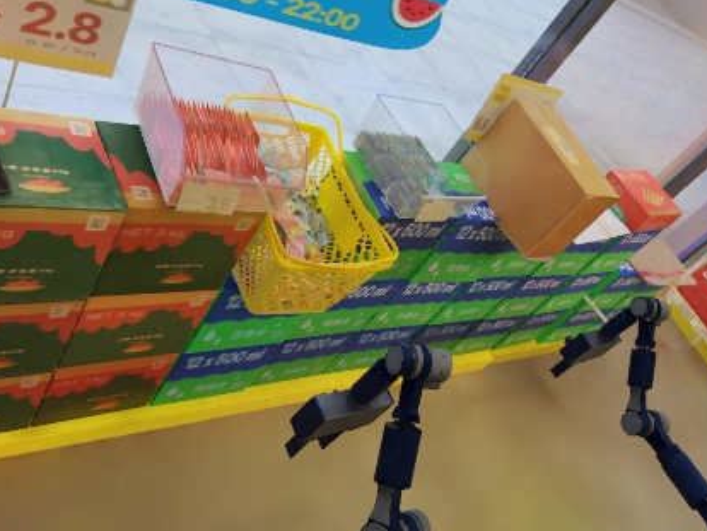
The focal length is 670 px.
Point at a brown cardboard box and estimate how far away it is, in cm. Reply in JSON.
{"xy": [555, 190], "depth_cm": 174.0}
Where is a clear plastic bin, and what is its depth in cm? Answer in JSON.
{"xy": [386, 123], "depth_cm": 158.0}
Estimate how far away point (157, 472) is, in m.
1.819
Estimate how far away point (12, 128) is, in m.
1.107
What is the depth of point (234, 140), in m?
1.343
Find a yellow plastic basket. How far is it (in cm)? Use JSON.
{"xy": [332, 207], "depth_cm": 166.7}
